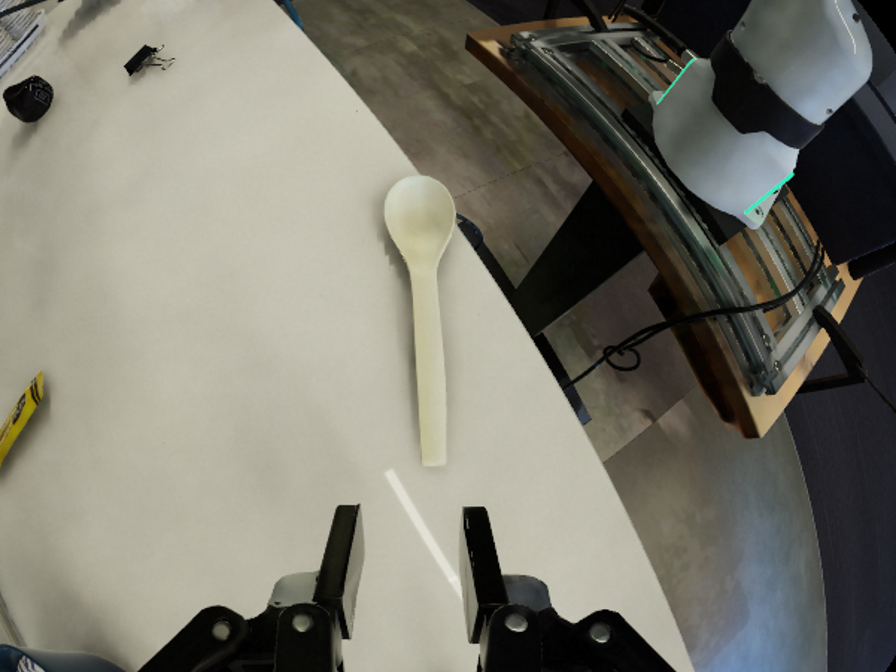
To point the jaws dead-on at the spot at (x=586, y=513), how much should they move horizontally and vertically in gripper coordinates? Right 0.087 m; down 0.046 m.
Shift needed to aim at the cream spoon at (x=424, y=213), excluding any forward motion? Right 0.005 m; up 0.090 m.
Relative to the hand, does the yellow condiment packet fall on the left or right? Left.
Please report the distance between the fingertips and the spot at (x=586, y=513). 0.108 m.
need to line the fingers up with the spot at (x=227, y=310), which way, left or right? Left.
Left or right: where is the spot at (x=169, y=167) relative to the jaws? Left.
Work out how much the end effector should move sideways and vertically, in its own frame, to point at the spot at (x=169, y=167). Left 0.170 m; up 0.137 m.
